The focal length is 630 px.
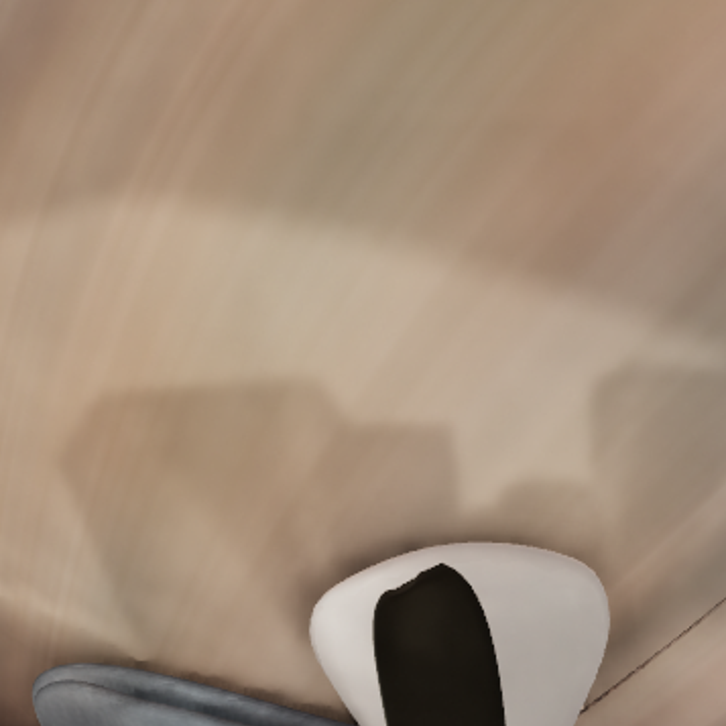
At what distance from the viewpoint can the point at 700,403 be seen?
0.068 m

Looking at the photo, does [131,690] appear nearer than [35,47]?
No

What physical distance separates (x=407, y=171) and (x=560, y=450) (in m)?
0.038

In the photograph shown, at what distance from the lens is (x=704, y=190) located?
0.061 metres

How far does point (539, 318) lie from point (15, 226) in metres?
0.073

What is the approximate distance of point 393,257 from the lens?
7.2 cm

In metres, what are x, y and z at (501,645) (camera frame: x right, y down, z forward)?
(0.016, 0.034, 0.070)

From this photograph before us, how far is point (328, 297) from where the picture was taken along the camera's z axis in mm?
75

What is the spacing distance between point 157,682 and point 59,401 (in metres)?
0.054

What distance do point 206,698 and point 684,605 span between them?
0.084m

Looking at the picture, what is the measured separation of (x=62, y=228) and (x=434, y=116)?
0.165 ft

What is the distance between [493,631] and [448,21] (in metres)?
0.070

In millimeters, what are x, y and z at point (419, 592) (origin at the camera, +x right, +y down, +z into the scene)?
(6, 26, 69)

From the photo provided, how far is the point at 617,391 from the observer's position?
0.071m

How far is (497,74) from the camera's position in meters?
0.063

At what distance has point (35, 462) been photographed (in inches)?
3.77

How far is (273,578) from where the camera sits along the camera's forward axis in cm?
9.2

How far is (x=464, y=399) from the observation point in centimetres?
7.6

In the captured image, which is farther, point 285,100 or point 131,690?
point 131,690

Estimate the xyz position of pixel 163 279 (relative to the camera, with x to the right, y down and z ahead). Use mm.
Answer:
(-26, -11, 80)
